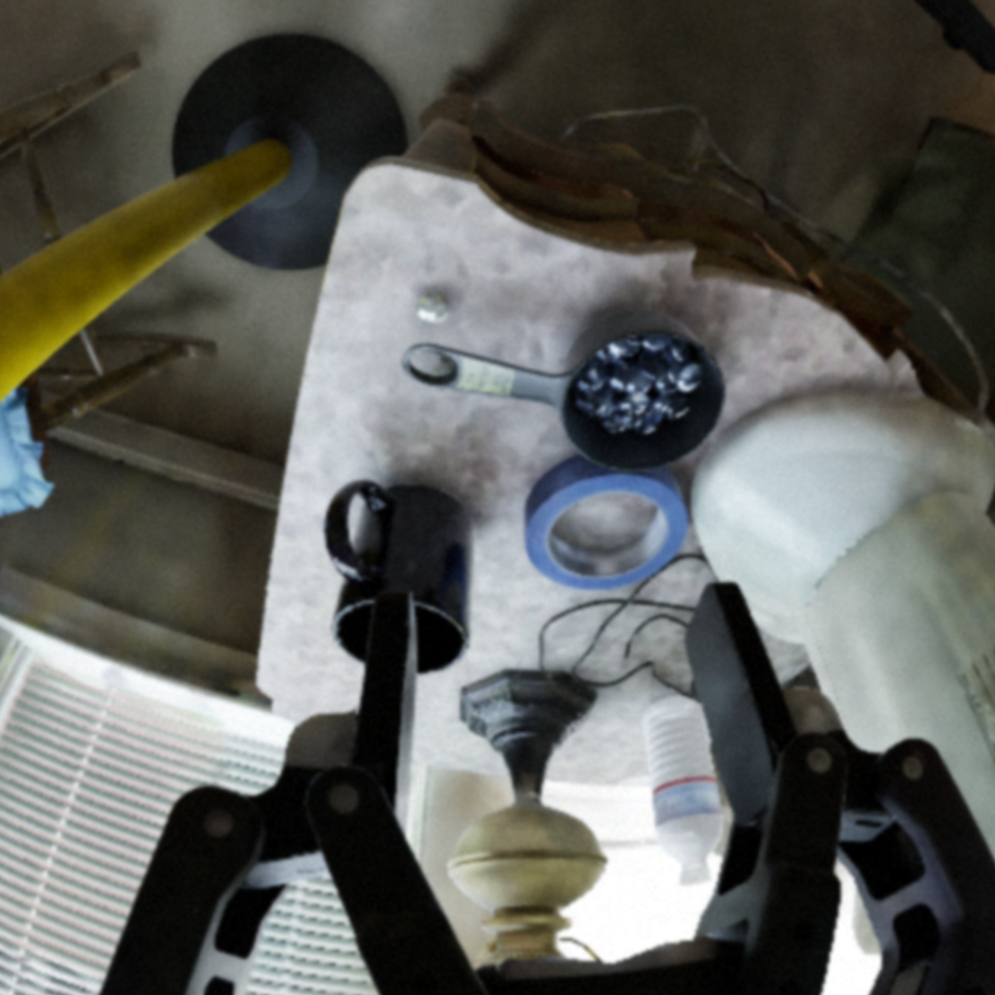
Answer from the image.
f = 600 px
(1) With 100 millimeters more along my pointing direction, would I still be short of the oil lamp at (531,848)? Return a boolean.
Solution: False
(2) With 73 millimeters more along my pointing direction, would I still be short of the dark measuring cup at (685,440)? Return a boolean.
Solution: True
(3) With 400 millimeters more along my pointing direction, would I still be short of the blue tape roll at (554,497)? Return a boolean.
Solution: False
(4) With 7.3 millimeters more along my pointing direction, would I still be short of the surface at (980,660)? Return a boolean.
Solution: True
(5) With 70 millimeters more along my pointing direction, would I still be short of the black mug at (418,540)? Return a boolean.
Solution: True
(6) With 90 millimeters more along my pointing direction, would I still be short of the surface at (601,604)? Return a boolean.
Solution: True
